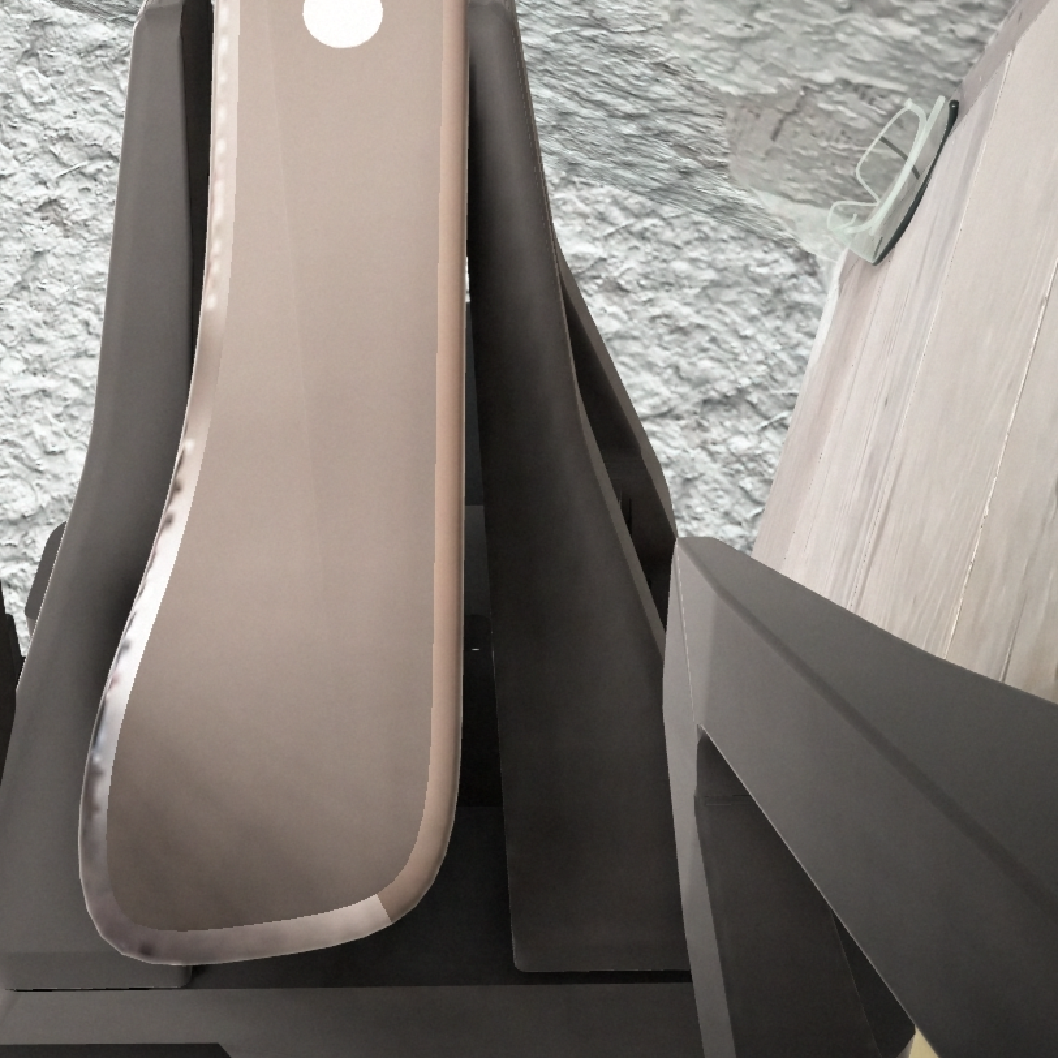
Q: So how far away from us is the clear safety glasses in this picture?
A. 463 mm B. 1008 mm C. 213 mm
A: B
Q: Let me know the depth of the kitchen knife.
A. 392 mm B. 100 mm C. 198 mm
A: B
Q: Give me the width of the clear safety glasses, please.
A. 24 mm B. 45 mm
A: B
